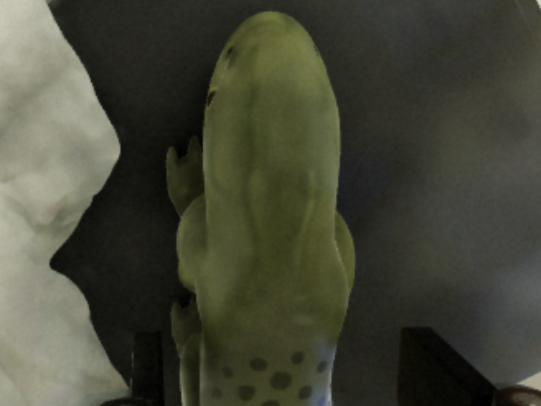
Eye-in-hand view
In the real scene, the green reptile toy located at column 282, row 317 and the surface at column 358, row 129 are separated by seven centimetres, point to point.
For the green reptile toy located at column 282, row 317 versus the surface at column 358, row 129, closer to the camera is the green reptile toy located at column 282, row 317.
The camera depth at the surface at column 294, row 358 is fifteen centimetres.
The surface at column 296, row 0 has a depth from the camera of sixteen centimetres.
In camera coordinates, the surface at column 170, row 284 has a depth of twenty centimetres.
Of the surface at column 38, row 304 and the surface at column 423, row 172, the one sitting further away is the surface at column 423, row 172.
